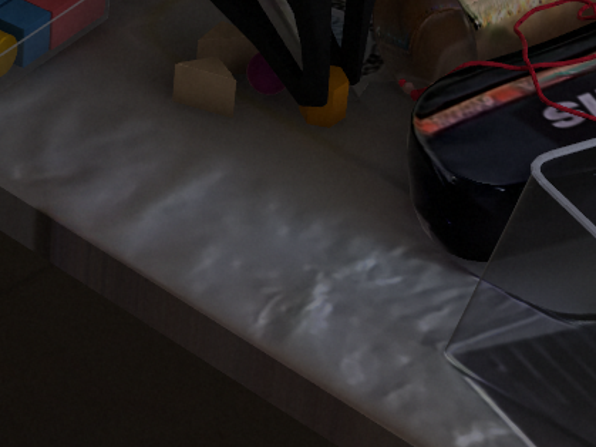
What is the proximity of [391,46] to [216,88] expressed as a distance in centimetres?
8.9

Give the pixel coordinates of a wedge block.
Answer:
(216, 90)

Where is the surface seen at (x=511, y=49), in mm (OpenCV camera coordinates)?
(92, -75, 1287)

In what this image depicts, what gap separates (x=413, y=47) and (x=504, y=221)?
151 mm

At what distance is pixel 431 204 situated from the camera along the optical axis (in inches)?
47.55

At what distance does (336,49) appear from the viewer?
129.5cm

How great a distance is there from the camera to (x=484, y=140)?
1.21 metres

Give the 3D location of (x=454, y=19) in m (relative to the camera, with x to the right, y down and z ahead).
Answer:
(0.068, -0.089, 1.297)

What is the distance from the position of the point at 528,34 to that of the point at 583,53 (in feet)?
0.15

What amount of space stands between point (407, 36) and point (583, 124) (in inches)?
5.10

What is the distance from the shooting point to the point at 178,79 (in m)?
1.29

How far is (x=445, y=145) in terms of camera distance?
47.45 inches

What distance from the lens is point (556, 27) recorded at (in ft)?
4.28

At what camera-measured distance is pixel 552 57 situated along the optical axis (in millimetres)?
1250

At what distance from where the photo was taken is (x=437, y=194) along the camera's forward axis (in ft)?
3.94
